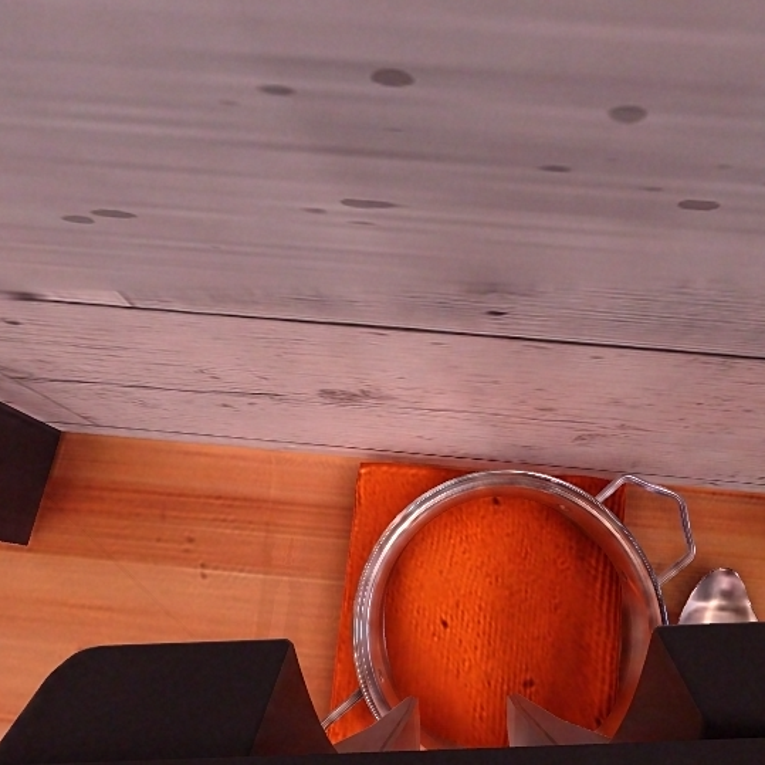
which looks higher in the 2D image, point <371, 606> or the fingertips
In the 2D image, point <371, 606> appears higher than the fingertips.

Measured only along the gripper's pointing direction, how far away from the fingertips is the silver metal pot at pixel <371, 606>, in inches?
Roughly 1.6 in.

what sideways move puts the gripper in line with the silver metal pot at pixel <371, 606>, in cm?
2.6 cm to the left, approximately.

